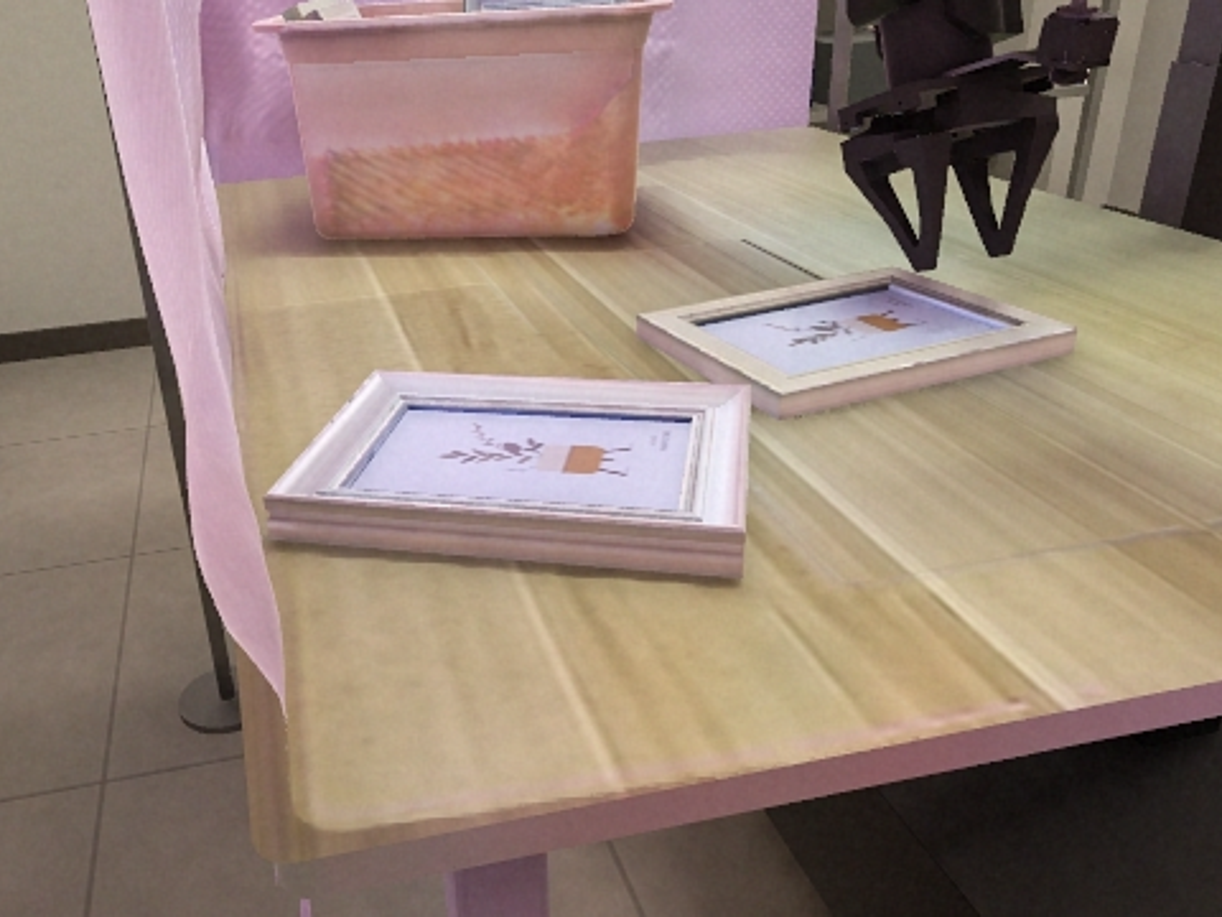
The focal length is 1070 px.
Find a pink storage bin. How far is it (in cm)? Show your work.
Location: (533, 146)
Edges: (297, 121), (638, 116)
Span in the image = √((638 - 297)² + (121 - 116)²) = 341 px
Actual span ≈ 27.1 cm
Distance = focal length · actual span / span in the image = 1070 · 27.1 / 341 = 85.0 cm
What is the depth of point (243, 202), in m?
1.078
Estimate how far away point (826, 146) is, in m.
1.166
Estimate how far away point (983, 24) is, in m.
0.584
